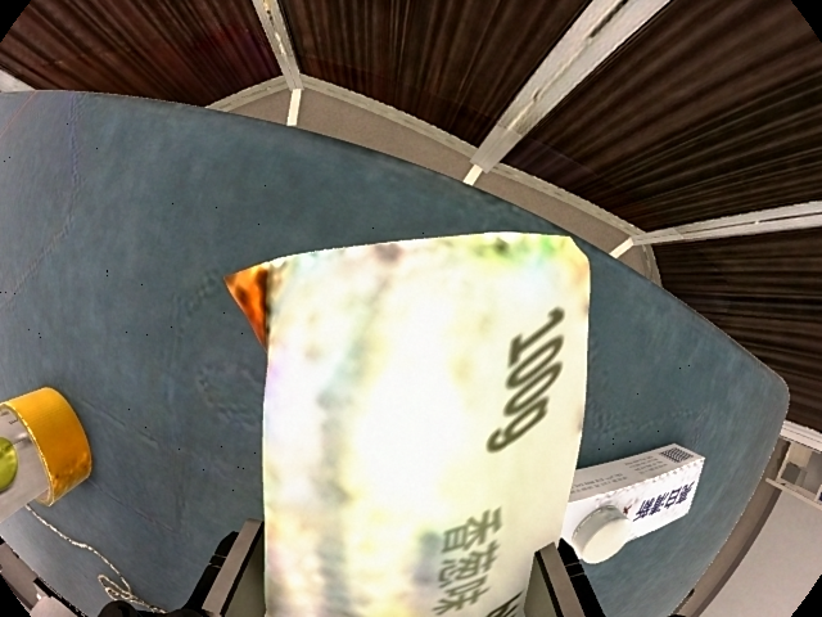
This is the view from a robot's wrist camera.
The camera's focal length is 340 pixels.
<question>Tool tip moves 2.7 centimetres along its heading. Still short of the tape roll afterwards?</question>
<answer>yes</answer>
<question>Which way is the tape roll from the fingertips, left or right, and how far?</question>
<answer>Something like 26.1 centimetres left.</answer>
